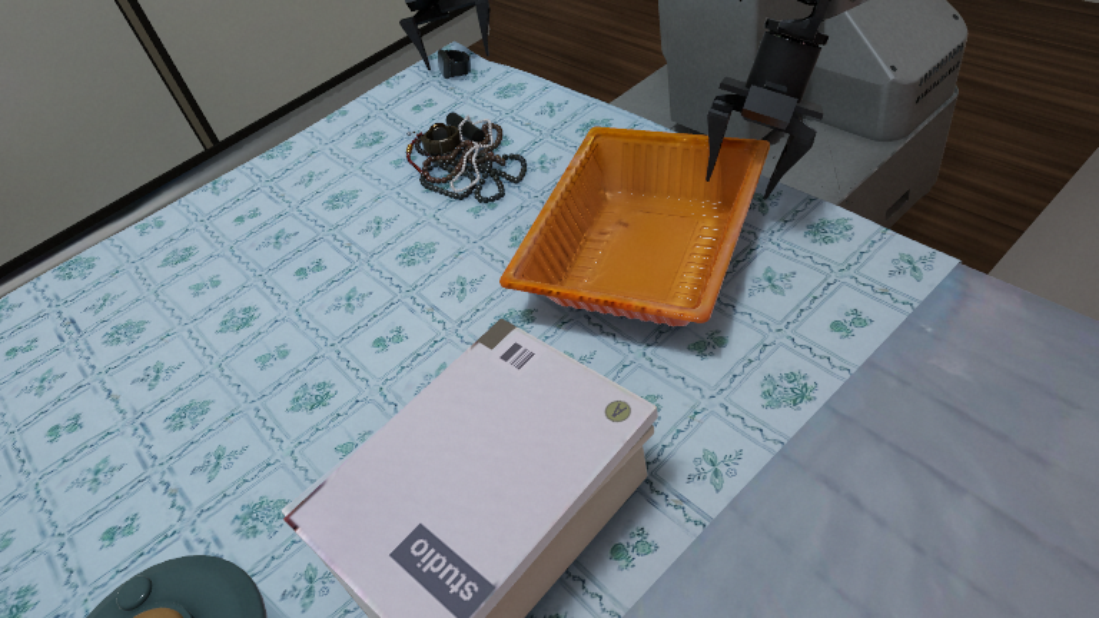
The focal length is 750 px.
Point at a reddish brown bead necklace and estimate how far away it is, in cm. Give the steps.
Position in the image: (434, 180)
Opposite edges: (423, 176), (473, 152)
Span in pixels = √((473 - 423)² + (176 - 152)²) = 55 px
Real span ≈ 7.2 cm
Depth = focal length · real span / span in pixels = 750 · 7.2 / 55 = 98.2 cm
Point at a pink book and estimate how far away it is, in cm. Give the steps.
Position in the image: (528, 445)
Opposite edges: (356, 595), (587, 367)
Span in pixels = √((587 - 356)² + (595 - 367)²) = 325 px
Real span ≈ 23.3 cm
Depth = focal length · real span / span in pixels = 750 · 23.3 / 325 = 53.8 cm
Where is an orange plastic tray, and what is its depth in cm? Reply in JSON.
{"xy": [607, 209], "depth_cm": 87.9}
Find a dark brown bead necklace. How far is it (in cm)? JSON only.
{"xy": [494, 173], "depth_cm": 95.5}
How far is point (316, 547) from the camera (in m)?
0.528
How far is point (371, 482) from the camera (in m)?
0.557
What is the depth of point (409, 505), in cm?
53.8
